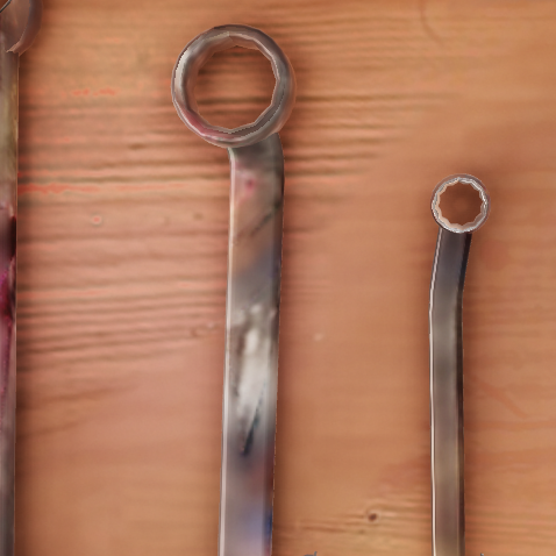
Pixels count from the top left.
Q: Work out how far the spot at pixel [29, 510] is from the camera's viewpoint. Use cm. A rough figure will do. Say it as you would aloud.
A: Thirty-three centimetres
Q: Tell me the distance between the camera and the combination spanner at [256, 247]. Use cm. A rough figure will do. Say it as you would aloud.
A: Thirty centimetres
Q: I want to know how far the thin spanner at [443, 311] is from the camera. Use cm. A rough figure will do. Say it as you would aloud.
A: Thirty centimetres
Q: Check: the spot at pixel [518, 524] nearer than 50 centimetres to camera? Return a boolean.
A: True
